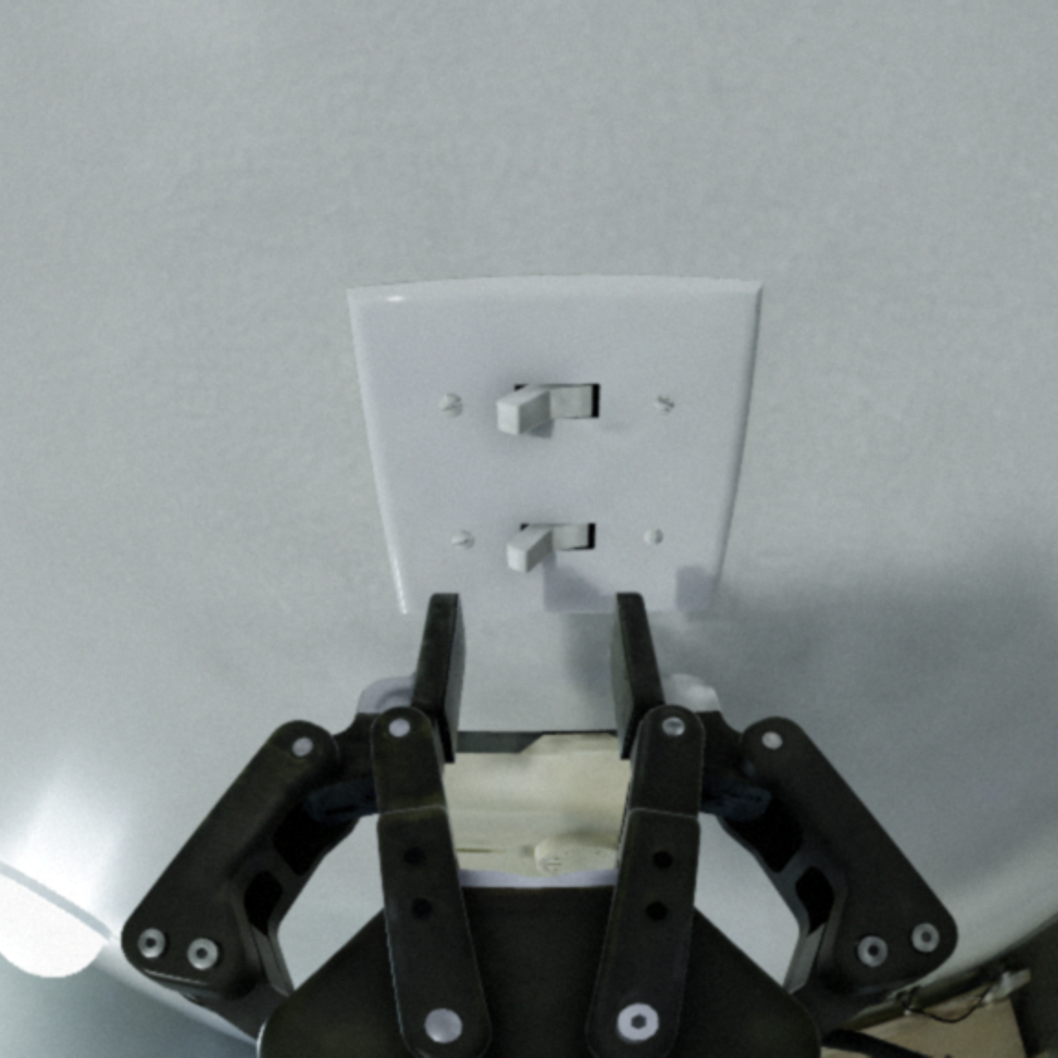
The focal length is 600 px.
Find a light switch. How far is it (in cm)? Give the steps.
Pixel: (575, 535)
Opposite edges: (509, 557), (581, 523)
Size in the image = √((581 - 509)² + (557 - 523)²) = 80 px
Real size ≈ 2.6 cm
Distance = focal length · real size / size in the image = 600 · 2.6 / 80 = 19.5 cm
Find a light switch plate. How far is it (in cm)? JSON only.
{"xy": [439, 371], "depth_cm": 15.8}
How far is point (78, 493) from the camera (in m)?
0.185
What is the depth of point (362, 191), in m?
0.134
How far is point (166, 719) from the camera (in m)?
0.260
